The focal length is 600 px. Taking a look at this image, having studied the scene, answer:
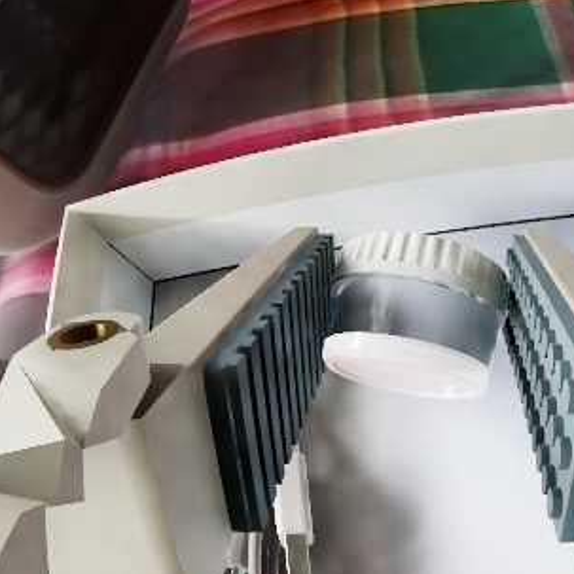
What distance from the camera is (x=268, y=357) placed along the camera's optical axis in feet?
0.200

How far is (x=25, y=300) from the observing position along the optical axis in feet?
0.533

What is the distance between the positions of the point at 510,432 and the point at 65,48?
0.454ft

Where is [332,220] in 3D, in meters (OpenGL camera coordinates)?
(0.009, 0.014, -0.125)

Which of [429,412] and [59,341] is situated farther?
[429,412]

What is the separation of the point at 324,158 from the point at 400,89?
0.059 meters

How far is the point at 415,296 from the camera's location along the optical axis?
0.265ft

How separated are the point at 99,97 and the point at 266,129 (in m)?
0.047

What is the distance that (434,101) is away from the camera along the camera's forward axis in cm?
14.7

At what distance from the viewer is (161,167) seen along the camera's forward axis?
16.6cm

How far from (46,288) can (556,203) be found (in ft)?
0.438

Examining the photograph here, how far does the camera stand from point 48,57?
0.443ft

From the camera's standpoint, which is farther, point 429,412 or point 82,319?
point 429,412

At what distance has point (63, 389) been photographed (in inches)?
1.41

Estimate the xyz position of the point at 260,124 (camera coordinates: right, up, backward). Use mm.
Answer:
(-8, 45, -161)

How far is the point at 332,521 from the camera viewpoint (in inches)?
4.31
